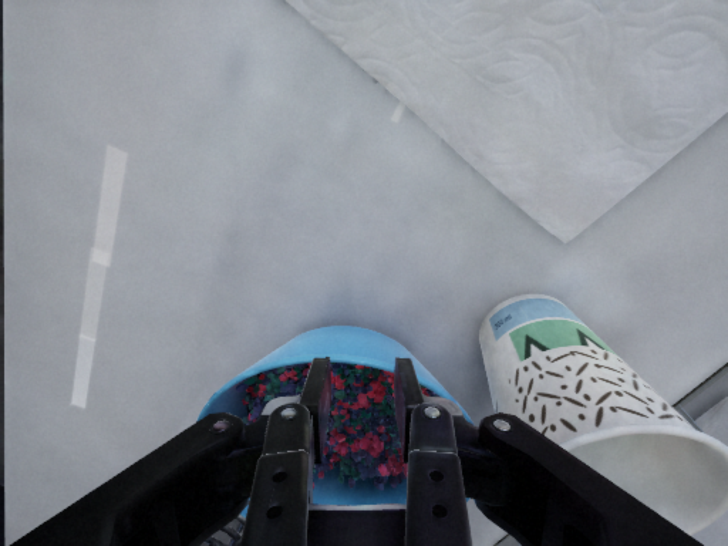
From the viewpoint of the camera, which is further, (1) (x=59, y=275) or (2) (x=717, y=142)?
(1) (x=59, y=275)

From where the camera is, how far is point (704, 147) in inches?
7.55

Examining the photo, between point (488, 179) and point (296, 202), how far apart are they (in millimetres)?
110

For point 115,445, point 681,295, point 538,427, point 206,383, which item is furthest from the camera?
point 115,445

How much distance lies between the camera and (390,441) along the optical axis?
0.27 metres

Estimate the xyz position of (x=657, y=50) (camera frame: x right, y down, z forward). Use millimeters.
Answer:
(136, -103, 171)

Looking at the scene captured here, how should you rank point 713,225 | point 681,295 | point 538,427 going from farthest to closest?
point 681,295
point 713,225
point 538,427

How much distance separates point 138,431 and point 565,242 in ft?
1.20

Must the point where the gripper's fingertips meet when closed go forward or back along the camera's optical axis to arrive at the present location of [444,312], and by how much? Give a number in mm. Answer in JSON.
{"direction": "forward", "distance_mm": 92}

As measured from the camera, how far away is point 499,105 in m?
0.18

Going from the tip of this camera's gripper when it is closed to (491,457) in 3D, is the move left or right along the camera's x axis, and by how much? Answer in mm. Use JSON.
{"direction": "right", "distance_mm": 36}

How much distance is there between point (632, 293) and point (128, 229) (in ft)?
1.05

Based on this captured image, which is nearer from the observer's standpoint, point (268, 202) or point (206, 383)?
point (268, 202)

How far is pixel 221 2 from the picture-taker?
0.17 m

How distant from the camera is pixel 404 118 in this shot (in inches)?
7.54

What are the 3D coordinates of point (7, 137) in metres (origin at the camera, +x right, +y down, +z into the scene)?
(-0.198, -0.076, 0.205)

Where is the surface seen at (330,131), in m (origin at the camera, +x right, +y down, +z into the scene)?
(-0.018, -0.075, 0.196)

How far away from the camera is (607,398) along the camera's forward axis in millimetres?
150

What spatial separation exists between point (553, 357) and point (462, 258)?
0.252 feet

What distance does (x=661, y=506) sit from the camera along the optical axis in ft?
0.56

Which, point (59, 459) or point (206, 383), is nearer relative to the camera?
point (206, 383)

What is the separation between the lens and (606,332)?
0.25 meters

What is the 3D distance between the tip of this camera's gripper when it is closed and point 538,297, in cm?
13.8

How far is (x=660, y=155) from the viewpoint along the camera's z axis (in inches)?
7.60

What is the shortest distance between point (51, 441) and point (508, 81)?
455mm

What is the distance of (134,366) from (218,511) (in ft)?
0.74

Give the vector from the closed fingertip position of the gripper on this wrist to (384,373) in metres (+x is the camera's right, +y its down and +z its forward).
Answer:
(0.014, 0.019, 0.079)
